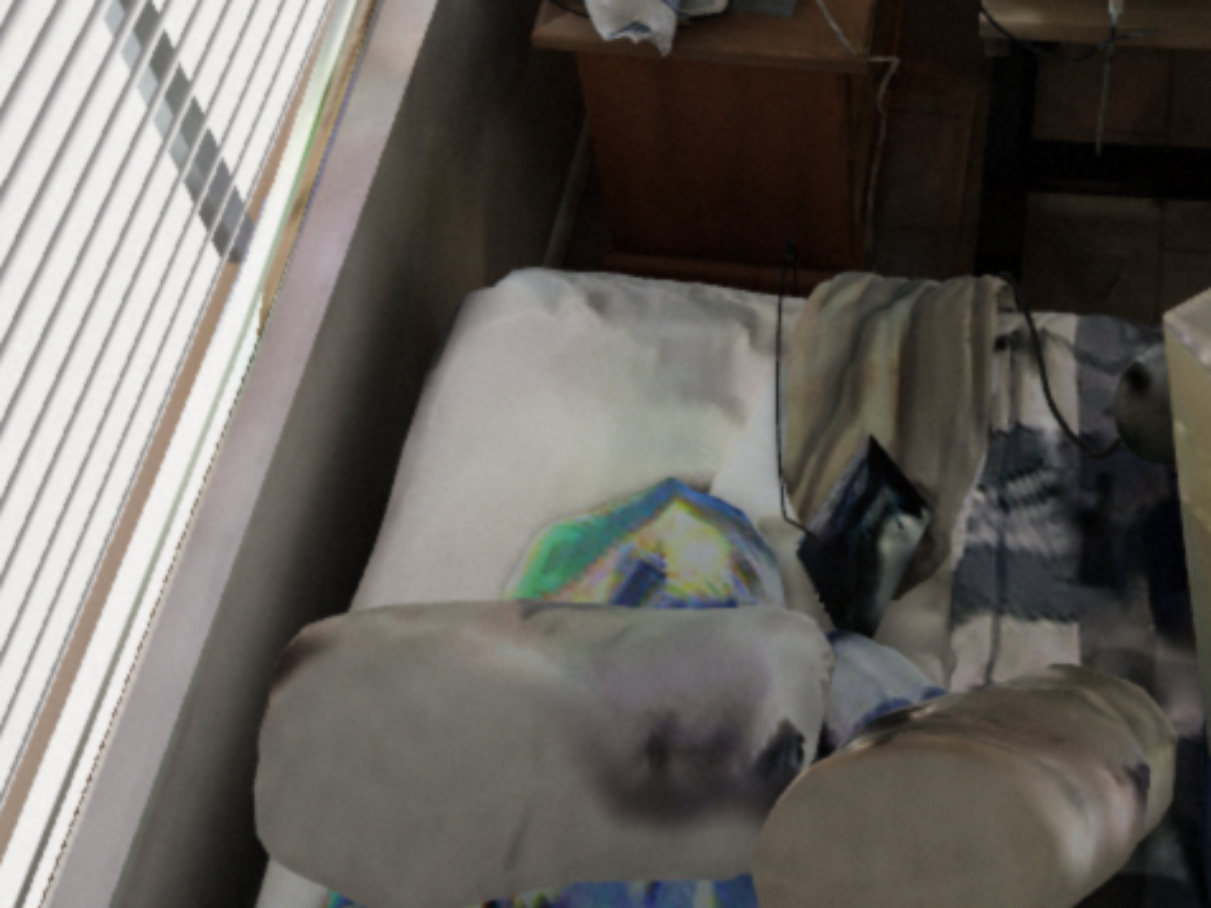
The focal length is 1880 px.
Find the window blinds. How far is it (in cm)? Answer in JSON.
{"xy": [95, 713], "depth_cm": 161.3}
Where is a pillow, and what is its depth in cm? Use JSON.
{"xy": [380, 797], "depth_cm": 151.5}
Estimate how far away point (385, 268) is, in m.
2.15
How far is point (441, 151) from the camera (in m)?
2.31
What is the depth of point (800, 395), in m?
2.03
